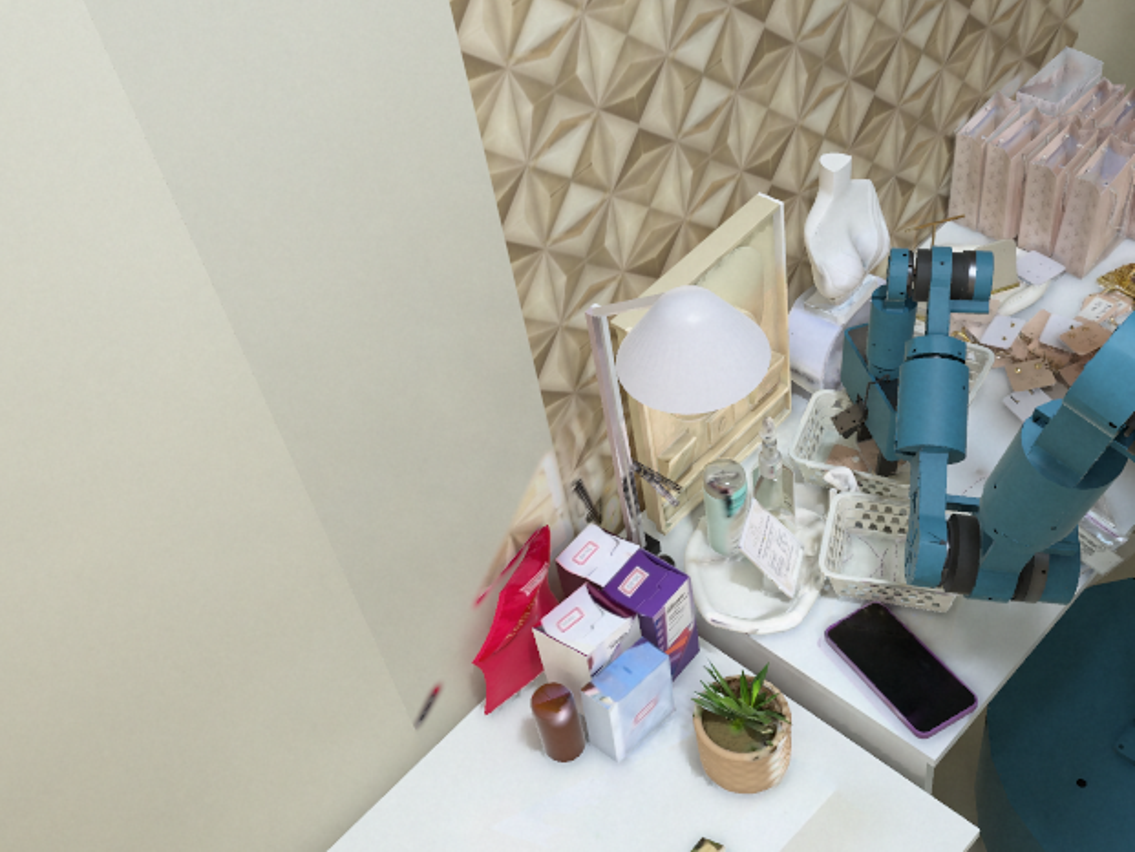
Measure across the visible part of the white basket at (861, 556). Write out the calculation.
True size ~ 12.2 cm
Edges: (883, 601), (901, 497)
Size in pixels = sqrt((901 - 883)**2 + (601 - 497)**2) = 106 px
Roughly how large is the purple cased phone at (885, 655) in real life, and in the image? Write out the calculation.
True size ~ 16.4 cm
Edges: (846, 616), (953, 723)
Size in pixels = sqrt((953 - 846)**2 + (723 - 616)**2) = 151 px
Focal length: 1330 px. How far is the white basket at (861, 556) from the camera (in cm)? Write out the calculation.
Distance = focal length * true size / size in pixels = 1330 * 12.2 / 106 = 153.1 cm
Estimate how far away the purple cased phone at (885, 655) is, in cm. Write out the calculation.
Distance = focal length * true size / size in pixels = 1330 * 16.4 / 151 = 144.5 cm
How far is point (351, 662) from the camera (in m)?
1.411
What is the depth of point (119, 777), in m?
1.241
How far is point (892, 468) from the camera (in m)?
1.606
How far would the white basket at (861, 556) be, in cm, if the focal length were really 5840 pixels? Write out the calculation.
Distance = focal length * true size / size in pixels = 5840 * 12.2 / 106 = 672.2 cm
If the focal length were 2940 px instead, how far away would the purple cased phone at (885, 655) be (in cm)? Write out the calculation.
Distance = focal length * true size / size in pixels = 2940 * 16.4 / 151 = 319.3 cm
